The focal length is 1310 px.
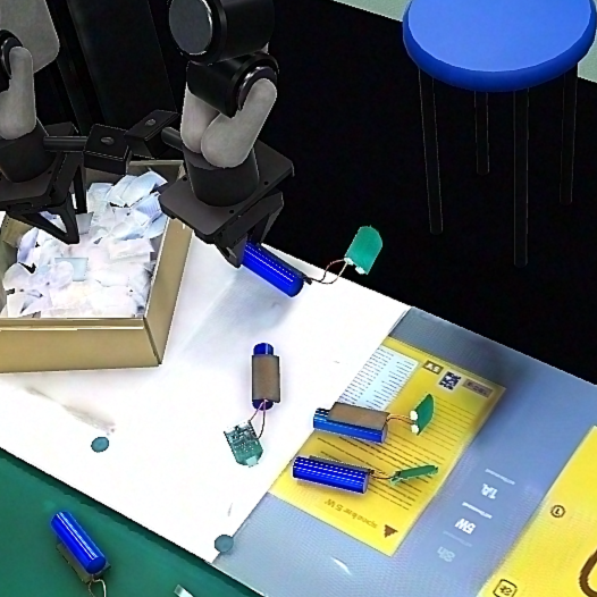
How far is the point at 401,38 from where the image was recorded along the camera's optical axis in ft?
8.975

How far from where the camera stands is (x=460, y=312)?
2240mm

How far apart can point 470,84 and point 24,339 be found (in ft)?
3.093

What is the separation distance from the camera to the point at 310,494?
1.167 m

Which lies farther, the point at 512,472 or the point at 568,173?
the point at 568,173

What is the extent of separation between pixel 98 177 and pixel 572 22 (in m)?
0.917

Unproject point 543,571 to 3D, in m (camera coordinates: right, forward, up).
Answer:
(0.204, 1.089, -0.228)

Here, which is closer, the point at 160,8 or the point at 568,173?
the point at 568,173

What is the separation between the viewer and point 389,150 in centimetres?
252.1

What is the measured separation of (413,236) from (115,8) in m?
0.982

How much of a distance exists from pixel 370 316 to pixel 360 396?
9.6cm

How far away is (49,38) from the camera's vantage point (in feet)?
4.653

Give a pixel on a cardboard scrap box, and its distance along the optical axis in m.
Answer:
(10, 343), 1.268 m

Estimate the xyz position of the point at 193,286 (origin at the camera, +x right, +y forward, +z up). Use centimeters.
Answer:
(-10.8, 134.4, 1.2)

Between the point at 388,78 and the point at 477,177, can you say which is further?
the point at 388,78

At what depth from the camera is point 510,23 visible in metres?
2.011

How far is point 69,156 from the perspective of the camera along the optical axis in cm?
127.9

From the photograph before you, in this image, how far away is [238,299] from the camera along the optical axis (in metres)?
1.325
